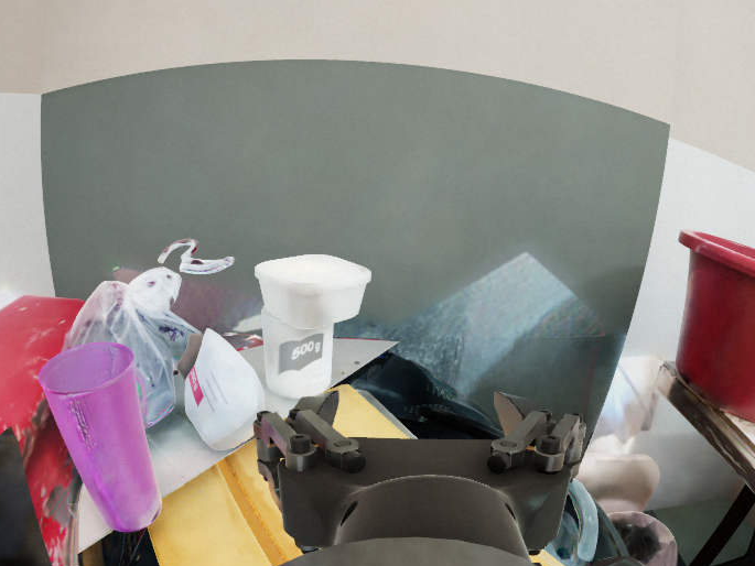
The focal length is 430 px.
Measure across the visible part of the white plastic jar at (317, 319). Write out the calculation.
True span ≈ 18.2 cm
Edge pixels: (310, 254), (325, 389)
Span in pixels = √((325 − 310)² + (389 − 254)²) = 136 px
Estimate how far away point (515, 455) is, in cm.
12.3
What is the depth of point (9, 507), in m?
0.011
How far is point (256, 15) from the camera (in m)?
0.627
